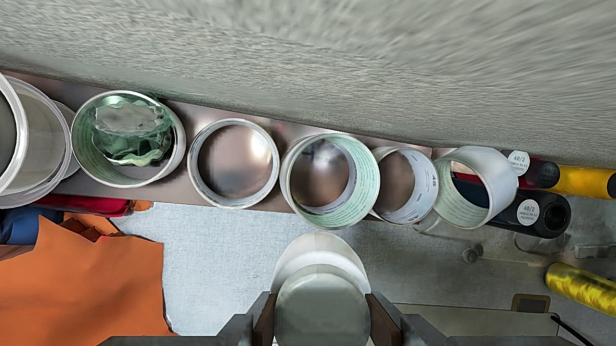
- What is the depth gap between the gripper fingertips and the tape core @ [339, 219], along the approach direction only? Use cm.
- 13.7 cm or so.
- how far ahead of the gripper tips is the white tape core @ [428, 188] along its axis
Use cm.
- I'd say 19.8 cm.
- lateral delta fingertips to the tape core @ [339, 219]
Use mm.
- Best guess: 22 mm right.
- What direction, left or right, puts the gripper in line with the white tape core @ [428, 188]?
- Right, as far as I can tell.
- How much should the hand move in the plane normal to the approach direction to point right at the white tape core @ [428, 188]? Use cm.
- It's 12.7 cm right and 6.9 cm up.
